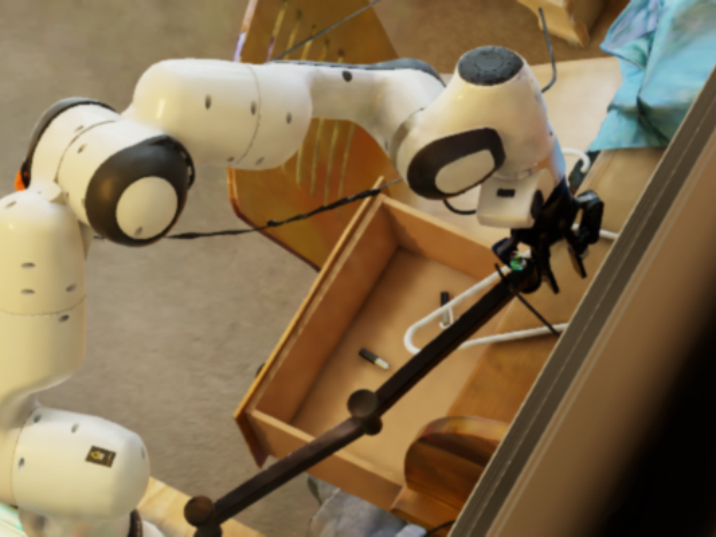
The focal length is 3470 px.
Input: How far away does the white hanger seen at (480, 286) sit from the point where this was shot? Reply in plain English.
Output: Maybe 4.08m.
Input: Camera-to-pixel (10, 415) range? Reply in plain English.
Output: Approximately 3.64m.
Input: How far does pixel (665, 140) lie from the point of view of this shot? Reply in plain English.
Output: Looks like 4.11m.
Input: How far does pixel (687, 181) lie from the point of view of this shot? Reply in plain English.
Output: The depth is 2.70m.
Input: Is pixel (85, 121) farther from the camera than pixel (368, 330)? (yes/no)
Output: no
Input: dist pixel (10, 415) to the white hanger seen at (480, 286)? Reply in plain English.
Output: Straight line: 0.69m.
